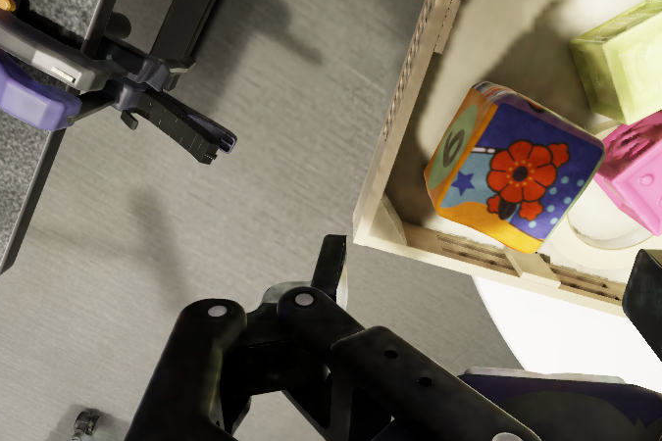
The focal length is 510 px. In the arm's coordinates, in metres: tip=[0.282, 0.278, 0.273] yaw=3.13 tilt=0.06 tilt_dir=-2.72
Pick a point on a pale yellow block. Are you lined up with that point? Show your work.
Pale yellow block: at (627, 58)
Going straight down, the gripper lands at: (410, 120)
Error right in the image ≈ 0.117 m
Error up in the image ≈ 0.047 m
Image right, in the arm's axes = (cos(yaw), sin(yaw)) = (cos(3.13), sin(3.13)) = (-1.000, 0.012)
Image up, in the arm's axes = (-sin(yaw), cos(yaw)) = (-0.012, -1.000)
Move = error right × image right + error up × image up = 0.117 × (-1.000, 0.012) + 0.047 × (-0.012, -1.000) = (-0.118, -0.046) m
Target = tip + move = (0.282, 0.278) + (-0.118, -0.046) = (0.164, 0.232) m
Length of the move = √((-0.118)² + (-0.046)²) = 0.127 m
Lined up (within 0.02 m)? 0.127 ≥ 0.02, so no
